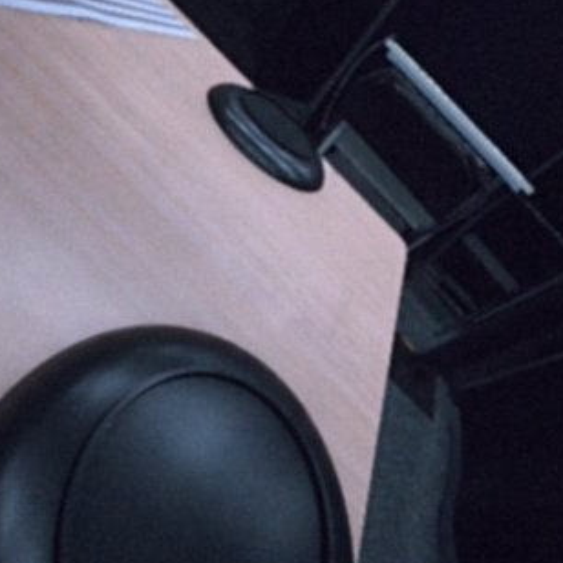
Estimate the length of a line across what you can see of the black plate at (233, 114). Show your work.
Physical size ≈ 19.8 cm
Edge pixels: (217, 84), (321, 188)
Size in pixels = √((321 - 217)² + (188 - 84)²) = 147 px
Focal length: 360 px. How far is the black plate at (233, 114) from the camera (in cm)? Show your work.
Distance from the camera = focal length · physical size / size in pixels = 360 · 19.8 / 147 = 48.5 cm
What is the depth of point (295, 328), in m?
0.306
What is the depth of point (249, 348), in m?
0.261
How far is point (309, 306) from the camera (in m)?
0.338
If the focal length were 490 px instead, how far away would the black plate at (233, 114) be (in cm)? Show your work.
Distance from the camera = focal length · physical size / size in pixels = 490 · 19.8 / 147 = 66.0 cm
